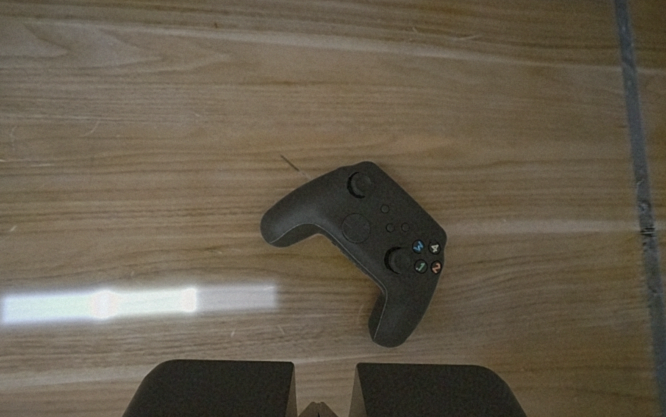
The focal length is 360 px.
> Point (31, 351) is less than 0.2 m from camera, true? Return JSON.
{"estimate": false}
> how far between point (116, 318) and point (142, 268)
Answer in m. Roughly is fine. Return JSON.
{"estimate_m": 0.04}
> Depth of point (142, 268) from the viewer? Answer in m. Roughly is fine. Return JSON.
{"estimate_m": 0.28}
